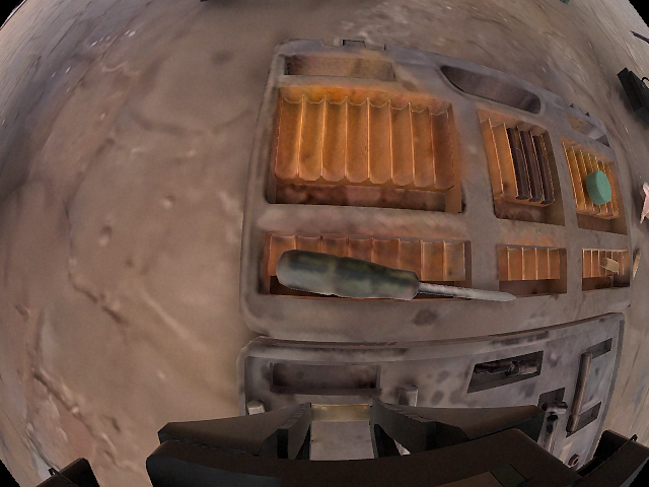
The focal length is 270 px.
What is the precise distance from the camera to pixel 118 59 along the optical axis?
19.1 cm

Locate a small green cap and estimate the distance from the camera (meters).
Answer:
[598, 185], 0.135 meters

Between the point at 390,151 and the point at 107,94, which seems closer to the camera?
the point at 390,151

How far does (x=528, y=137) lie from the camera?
151 millimetres

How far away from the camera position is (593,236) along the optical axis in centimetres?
13.4

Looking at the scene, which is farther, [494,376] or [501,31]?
[501,31]

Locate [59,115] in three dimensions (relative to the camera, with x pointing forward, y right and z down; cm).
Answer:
(18.3, -32.3, -15.6)

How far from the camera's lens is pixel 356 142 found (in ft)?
0.518

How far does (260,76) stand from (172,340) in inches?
8.11

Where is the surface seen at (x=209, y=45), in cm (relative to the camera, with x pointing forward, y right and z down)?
(18.7, -10.8, -18.6)

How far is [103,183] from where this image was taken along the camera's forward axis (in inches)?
6.67

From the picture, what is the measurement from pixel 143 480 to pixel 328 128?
33.2 centimetres

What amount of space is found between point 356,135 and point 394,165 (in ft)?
0.101

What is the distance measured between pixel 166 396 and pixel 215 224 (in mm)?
130

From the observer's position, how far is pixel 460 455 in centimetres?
3.0

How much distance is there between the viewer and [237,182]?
0.168 metres

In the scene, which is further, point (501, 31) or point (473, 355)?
point (501, 31)

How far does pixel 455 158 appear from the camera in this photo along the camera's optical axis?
14.4 centimetres

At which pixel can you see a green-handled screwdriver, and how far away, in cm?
(391, 281), 12.1 cm
